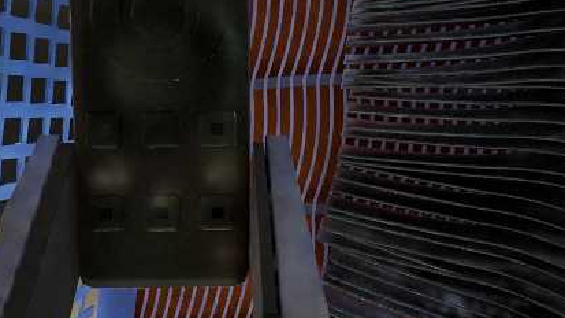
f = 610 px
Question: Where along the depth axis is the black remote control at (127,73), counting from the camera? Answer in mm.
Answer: 109mm

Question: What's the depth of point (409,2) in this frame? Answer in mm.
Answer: 242mm

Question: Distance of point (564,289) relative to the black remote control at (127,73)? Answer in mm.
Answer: 203mm

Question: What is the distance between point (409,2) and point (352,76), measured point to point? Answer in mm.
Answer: 36mm

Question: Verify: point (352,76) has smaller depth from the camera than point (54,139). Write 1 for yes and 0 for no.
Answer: 0

